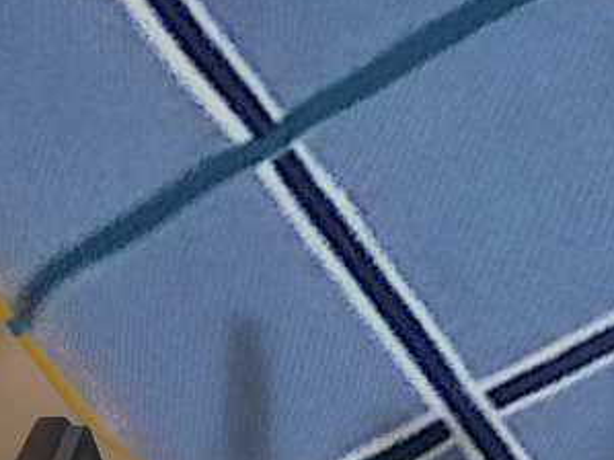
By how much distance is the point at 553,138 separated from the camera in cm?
21.0

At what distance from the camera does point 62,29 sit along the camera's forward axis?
22.1 cm

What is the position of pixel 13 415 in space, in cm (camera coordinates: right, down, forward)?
(-27.8, 17.9, 103.6)

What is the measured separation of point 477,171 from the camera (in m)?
0.22

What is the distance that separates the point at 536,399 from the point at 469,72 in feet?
0.27

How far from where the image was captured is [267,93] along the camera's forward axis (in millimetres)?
218

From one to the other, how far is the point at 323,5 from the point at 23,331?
0.11 meters

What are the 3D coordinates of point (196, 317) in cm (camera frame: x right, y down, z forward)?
(-2.5, 2.0, 24.3)

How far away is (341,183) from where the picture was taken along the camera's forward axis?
223 mm

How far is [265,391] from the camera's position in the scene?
24.8cm

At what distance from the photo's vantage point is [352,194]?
224mm

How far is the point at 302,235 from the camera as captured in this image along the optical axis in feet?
0.75

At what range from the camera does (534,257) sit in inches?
8.72

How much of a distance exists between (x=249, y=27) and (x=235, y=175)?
3.4 centimetres

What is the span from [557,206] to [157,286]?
0.10 meters

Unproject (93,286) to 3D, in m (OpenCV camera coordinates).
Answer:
(-0.048, 0.013, 0.245)
